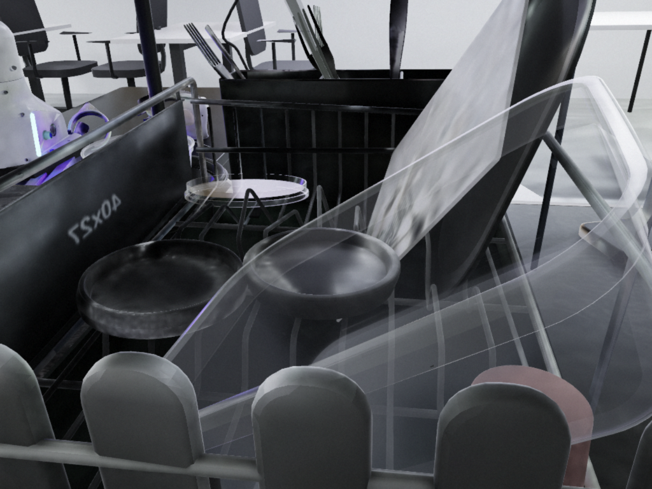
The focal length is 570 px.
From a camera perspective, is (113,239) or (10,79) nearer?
(113,239)

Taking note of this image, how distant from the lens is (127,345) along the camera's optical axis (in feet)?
1.277

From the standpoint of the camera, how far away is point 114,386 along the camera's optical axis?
0.127m

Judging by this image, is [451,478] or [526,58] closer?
[451,478]

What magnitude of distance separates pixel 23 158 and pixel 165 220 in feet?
2.273

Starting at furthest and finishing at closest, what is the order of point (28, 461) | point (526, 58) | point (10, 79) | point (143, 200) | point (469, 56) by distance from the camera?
point (10, 79), point (143, 200), point (469, 56), point (526, 58), point (28, 461)

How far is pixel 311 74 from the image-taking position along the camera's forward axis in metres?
0.541

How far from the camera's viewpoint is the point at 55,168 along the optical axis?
1027 mm

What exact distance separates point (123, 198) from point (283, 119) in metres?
0.182

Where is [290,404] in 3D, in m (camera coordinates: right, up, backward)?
(-0.008, -0.034, -0.121)

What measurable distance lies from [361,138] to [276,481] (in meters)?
0.403

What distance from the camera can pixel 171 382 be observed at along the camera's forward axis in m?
0.126

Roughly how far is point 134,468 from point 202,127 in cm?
129.0

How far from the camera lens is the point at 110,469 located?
0.140 m

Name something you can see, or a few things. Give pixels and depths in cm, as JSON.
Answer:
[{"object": "utensil", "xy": [293, 8], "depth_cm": 48.3}, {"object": "round disc", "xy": [238, 184], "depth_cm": 49.6}, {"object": "fork", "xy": [220, 72], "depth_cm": 50.3}, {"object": "knife", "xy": [399, 39], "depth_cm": 46.5}]

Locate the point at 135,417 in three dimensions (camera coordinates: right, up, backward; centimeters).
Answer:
(-4.4, -4.0, -13.0)

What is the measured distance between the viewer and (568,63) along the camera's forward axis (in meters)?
0.268

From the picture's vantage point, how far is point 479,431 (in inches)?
4.57
